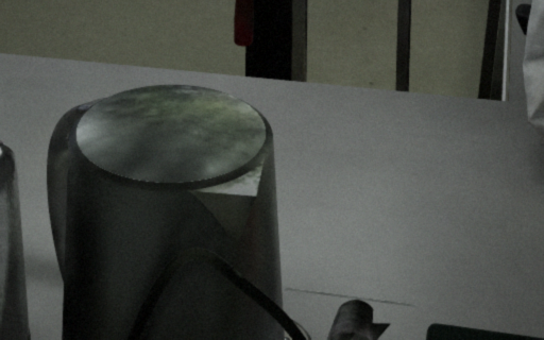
Query: Determine whether the spot at (x=177, y=251) or the spot at (x=342, y=205) is closer to the camera.
Result: The spot at (x=177, y=251)
Query: If you measured from the camera, would the spot at (x=162, y=292) or the spot at (x=5, y=117) be closer?
Result: The spot at (x=162, y=292)
Query: is the spot at (x=175, y=75) further away than 20 in from cam
Reply YES or NO.
Result: YES
Query: Could you work out the distance between the spot at (x=162, y=292) and the spot at (x=177, y=251)? Round it.
Result: 1 in
Query: Find the distance between the spot at (x=215, y=308) and the camera. Round it.
Result: 35 in
Query: What's the z-distance of the spot at (x=78, y=307) from the camera? Round it.
Result: 35 in
Query: How far is it from the spot at (x=78, y=307) over to the spot at (x=215, y=308)? Round it.
Result: 3 in
